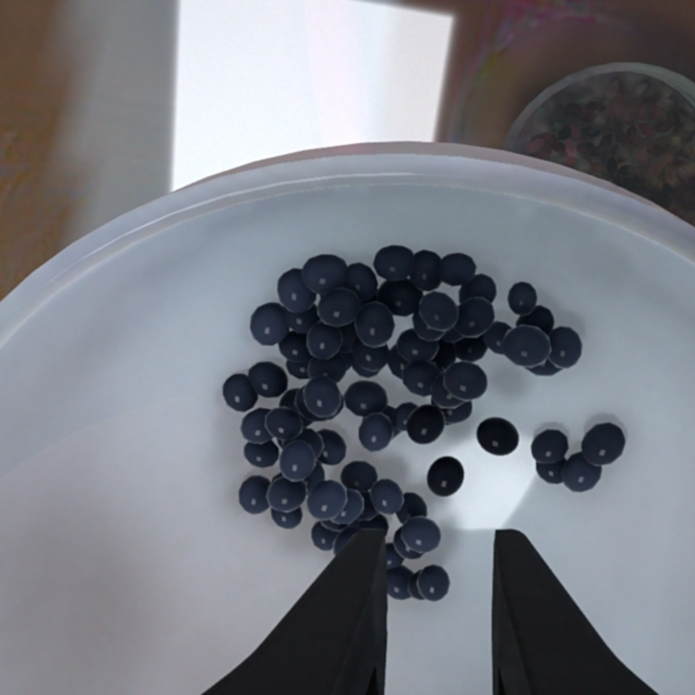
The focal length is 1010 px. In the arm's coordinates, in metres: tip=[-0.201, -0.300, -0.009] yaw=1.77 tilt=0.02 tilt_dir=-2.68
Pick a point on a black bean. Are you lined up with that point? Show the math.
Black bean: pixel (430, 427)
Where the gripper would land: (445, 398)
Error right in the image ≈ -0.003 m
Error up in the image ≈ -0.008 m
Image right, in the arm's axes = (cos(yaw), sin(yaw)) = (cos(1.77), sin(1.77)) = (-0.198, 0.980)
Image up, in the arm's axes = (-sin(yaw), cos(yaw)) = (-0.980, -0.198)
Move = error right × image right + error up × image up = -0.003 × (-0.198, 0.980) + (-0.008) × (-0.980, -0.198) = (0.008, -0.001) m
New position = tip + move = (-0.201, -0.300) + (0.008, -0.001) = (-0.193, -0.301) m
Distance to move = √(0.008² + (-0.001)²) = 0.008 m
Lined up (within 0.02 m)? 0.008 < 0.02, so yes
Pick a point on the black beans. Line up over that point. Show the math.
Black beans: pixel (366, 322)
Where the gripper would land: (445, 398)
Error right in the image ≈ -0.011 m
Error up in the image ≈ 0.010 m
Image right, in the arm's axes = (cos(yaw), sin(yaw)) = (cos(1.77), sin(1.77)) = (-0.198, 0.980)
Image up, in the arm's axes = (-sin(yaw), cos(yaw)) = (-0.980, -0.198)
Move = error right × image right + error up × image up = -0.011 × (-0.198, 0.980) + 0.010 × (-0.980, -0.198) = (-0.008, -0.013) m
New position = tip + move = (-0.201, -0.300) + (-0.008, -0.013) = (-0.209, -0.313) m
Distance to move = √((-0.008)² + (-0.013)²) = 0.015 m
Lined up to begin with (within 0.02 m)? 0.015 < 0.02, so yes
